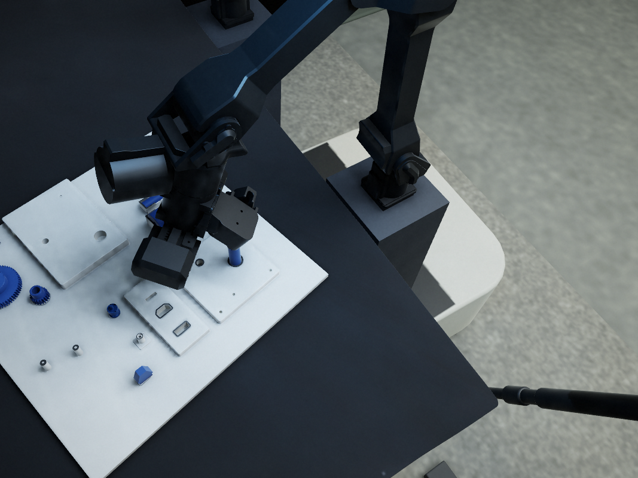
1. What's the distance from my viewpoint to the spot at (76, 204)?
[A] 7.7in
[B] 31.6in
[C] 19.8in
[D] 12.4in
B
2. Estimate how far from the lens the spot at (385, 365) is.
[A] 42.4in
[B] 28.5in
B
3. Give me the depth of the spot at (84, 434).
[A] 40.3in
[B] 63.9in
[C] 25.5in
C
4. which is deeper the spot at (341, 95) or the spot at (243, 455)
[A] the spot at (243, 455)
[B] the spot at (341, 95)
B
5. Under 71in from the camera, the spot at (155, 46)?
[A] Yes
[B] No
A
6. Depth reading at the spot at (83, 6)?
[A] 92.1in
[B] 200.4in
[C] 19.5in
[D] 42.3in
D
